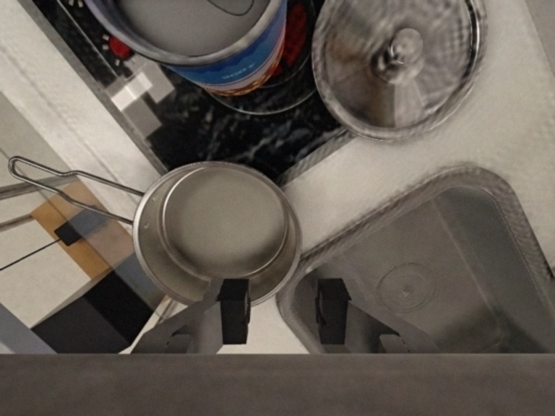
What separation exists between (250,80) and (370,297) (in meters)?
0.238

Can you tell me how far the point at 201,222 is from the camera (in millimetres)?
179

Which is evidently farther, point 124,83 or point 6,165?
point 6,165

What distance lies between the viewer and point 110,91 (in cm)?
16.0

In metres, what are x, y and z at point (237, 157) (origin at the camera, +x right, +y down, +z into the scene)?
(-0.025, -0.032, 0.170)

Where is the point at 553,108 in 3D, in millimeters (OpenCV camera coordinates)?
(170, -61, 166)

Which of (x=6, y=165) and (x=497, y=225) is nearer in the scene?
(x=497, y=225)

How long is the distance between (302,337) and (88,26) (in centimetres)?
24.3

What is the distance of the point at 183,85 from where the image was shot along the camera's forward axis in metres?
0.159

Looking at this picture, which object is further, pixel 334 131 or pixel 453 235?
pixel 453 235

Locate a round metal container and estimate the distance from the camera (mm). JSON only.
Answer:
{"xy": [188, 248], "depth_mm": 186}

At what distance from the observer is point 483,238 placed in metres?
0.221

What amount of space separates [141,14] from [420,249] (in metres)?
0.273

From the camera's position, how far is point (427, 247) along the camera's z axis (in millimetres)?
261

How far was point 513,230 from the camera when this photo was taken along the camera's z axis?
0.183 meters

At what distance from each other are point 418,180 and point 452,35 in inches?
3.25

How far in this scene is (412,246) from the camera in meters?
0.261

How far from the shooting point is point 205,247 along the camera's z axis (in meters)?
0.186
